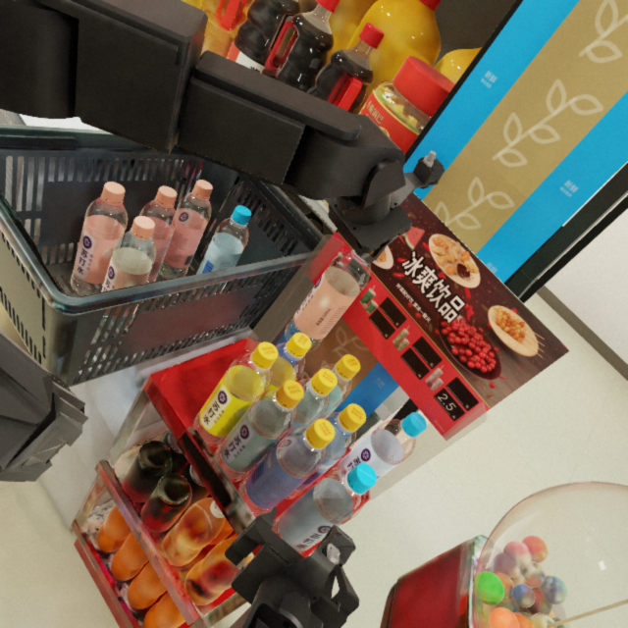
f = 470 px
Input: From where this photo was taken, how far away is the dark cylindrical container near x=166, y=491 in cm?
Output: approx. 81 cm
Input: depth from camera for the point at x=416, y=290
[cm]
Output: approx. 66 cm
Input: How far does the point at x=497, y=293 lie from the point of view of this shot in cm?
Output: approx. 59 cm
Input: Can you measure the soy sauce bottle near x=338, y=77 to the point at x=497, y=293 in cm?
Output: approx. 48 cm
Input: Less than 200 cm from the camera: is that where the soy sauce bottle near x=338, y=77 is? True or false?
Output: true
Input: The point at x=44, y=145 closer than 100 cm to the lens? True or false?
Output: true
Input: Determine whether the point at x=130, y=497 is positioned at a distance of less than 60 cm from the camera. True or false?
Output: false
